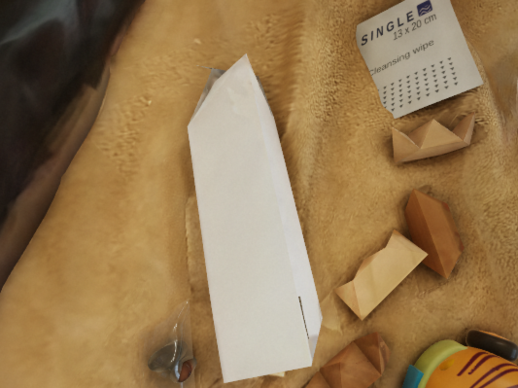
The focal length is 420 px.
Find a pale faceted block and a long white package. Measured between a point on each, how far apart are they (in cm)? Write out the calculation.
Pale faceted block: pixel (355, 293), depth ≈ 28.1 cm
Long white package: pixel (234, 198), depth ≈ 26.0 cm
Offset across the image ≈ 10.2 cm
Depth offset = 28.1 − 26.0 = 2.1 cm
Distance = √(offset across the image² + depth offset²) = √(10.2² + 2.1²) = 10.4 cm
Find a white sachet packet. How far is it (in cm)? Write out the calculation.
Position in the image: (395, 41)
Edge pixels: (396, 4), (435, 101)
Apparent size = √((435 − 396)² + (101 − 4)²) = 105 px
Real size ≈ 7.9 cm
Depth = focal length × real size / apparent size = 420 × 7.9 / 105 = 31.6 cm
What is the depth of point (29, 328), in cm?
31.5
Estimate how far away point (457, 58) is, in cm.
29.8
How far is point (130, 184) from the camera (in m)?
0.322
